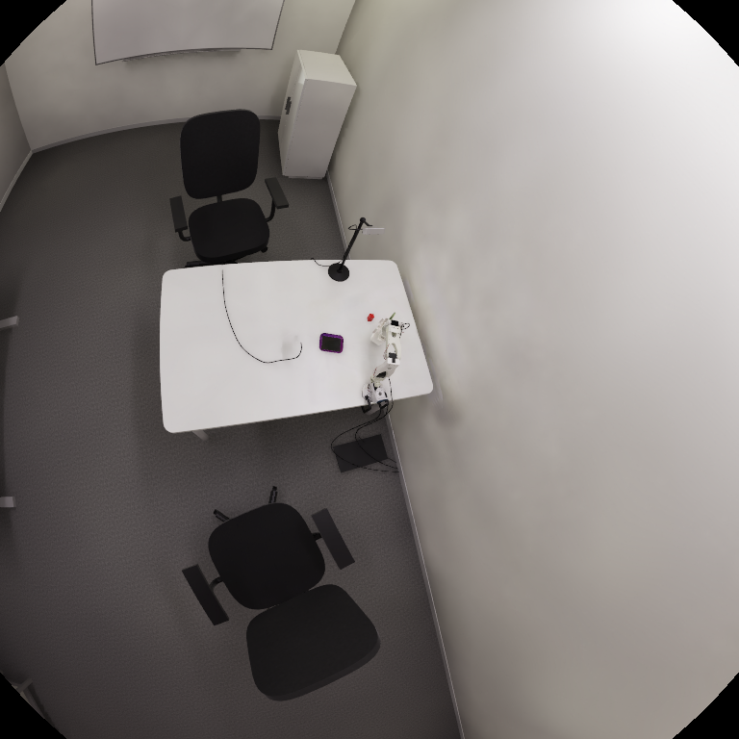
depth reading for point column 231, row 580: 117 centimeters.
measured depth of point column 580, row 80: 57 centimeters.
less depth (point column 374, row 459 vs point column 223, row 390): Point column 223, row 390.
